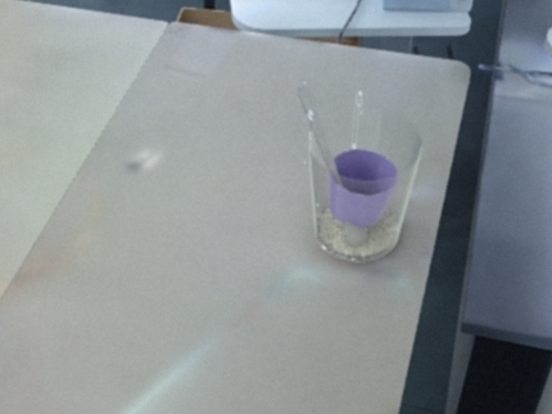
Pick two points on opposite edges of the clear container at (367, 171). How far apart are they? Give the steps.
Actual size: about 16.3 cm
Edges: (358, 91), (377, 258)
Size in pixels = sqrt((377 - 358)^2 + (258 - 91)^2) = 168 px
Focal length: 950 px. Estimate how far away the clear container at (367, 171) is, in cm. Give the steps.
Depth = focal length * actual size / size in pixels = 950 * 16.3 / 168 = 92.2 cm
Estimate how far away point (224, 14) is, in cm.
201.3
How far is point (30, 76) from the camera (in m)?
1.19
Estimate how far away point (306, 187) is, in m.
1.01
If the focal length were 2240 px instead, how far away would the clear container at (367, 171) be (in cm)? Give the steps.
Depth = focal length * actual size / size in pixels = 2240 * 16.3 / 168 = 217.3 cm
